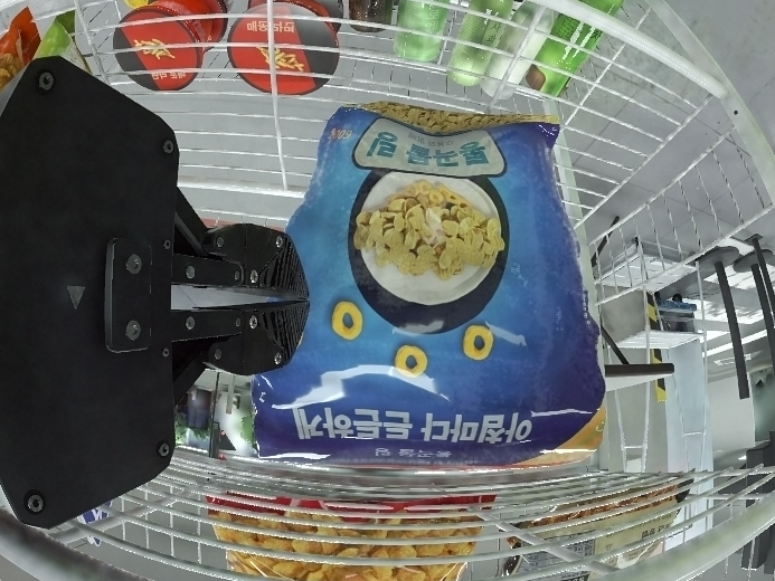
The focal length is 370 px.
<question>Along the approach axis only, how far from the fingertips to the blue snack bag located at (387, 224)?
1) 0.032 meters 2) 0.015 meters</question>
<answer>1) 0.032 meters</answer>
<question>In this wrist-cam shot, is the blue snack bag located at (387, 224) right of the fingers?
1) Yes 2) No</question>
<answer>1) Yes</answer>
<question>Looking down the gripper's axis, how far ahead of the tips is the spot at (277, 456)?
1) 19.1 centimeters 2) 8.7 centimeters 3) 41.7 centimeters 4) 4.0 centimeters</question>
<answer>4) 4.0 centimeters</answer>
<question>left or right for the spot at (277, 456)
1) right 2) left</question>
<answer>2) left</answer>
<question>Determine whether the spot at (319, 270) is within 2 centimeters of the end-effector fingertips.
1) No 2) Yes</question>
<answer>1) No</answer>
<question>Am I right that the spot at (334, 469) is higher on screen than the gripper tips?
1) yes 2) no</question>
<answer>2) no</answer>
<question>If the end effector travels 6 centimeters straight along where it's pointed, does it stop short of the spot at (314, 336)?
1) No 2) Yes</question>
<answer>1) No</answer>
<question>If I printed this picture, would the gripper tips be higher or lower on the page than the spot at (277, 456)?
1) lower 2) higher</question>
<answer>2) higher</answer>
